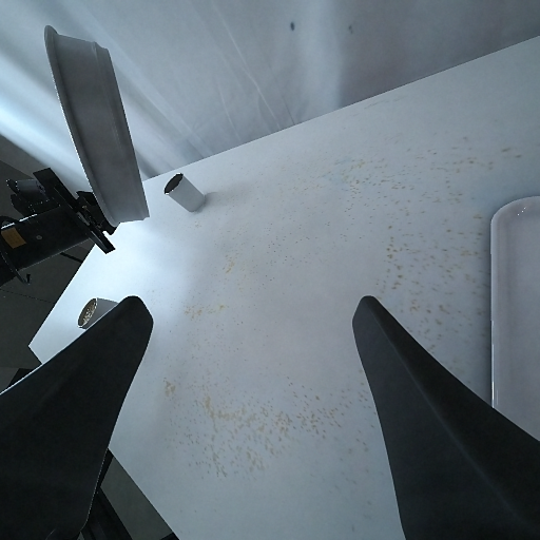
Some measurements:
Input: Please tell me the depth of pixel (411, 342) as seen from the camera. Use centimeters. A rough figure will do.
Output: Looking through the camera, pixel (411, 342) is about 7 centimeters away.
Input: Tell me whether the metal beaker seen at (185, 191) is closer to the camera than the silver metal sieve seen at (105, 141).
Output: No
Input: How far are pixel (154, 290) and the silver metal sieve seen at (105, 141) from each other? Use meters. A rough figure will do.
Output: The distance from pixel (154, 290) to the silver metal sieve seen at (105, 141) is 0.37 meters.
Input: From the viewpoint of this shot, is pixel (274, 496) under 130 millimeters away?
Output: No
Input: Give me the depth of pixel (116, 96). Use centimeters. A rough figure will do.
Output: Pixel (116, 96) has a depth from the camera of 21 centimeters.
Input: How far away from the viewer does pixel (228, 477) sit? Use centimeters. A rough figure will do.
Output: The depth of pixel (228, 477) is 25 centimeters.
